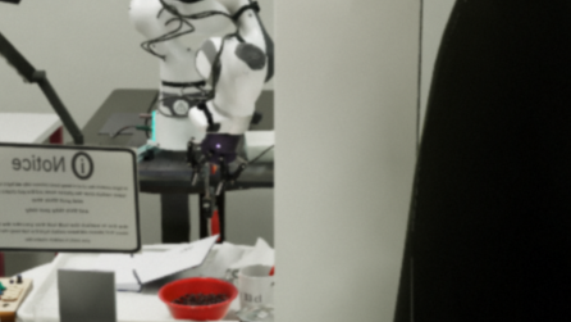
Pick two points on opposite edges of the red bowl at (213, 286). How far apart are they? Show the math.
Actual size: about 14.9 cm
Edges: (160, 298), (234, 298)
Apparent size = 234 - 160 = 74 px
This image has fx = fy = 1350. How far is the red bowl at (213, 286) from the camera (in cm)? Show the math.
Depth = focal length * actual size / apparent size = 1350 * 14.9 / 74 = 271.8 cm
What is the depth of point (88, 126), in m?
3.756
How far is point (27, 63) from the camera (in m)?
3.427
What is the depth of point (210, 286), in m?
2.819
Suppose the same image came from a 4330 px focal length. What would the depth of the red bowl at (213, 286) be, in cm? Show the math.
Depth = focal length * actual size / apparent size = 4330 * 14.9 / 74 = 871.9 cm
